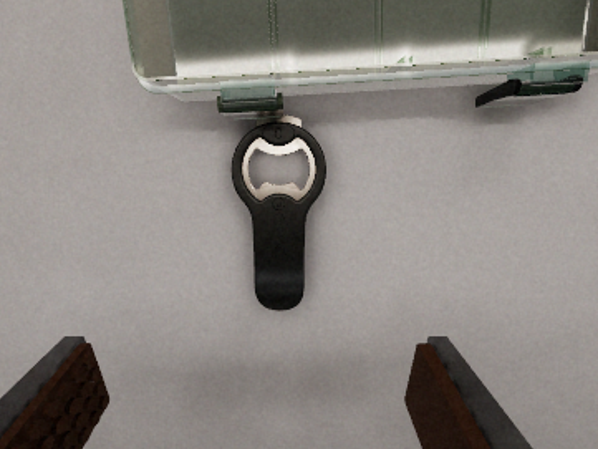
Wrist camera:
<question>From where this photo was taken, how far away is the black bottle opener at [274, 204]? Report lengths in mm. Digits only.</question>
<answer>147</answer>
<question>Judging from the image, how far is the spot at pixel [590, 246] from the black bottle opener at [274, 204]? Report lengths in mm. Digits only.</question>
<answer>170</answer>
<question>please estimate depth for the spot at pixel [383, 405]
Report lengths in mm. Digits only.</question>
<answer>184</answer>
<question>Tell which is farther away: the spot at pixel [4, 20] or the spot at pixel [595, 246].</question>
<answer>spot at pixel [595, 246]</answer>
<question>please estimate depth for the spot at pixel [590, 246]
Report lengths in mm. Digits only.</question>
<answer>168</answer>
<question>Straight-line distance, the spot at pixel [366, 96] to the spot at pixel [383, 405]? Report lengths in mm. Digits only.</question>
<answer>175</answer>
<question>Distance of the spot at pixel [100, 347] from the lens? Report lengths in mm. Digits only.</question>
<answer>170</answer>
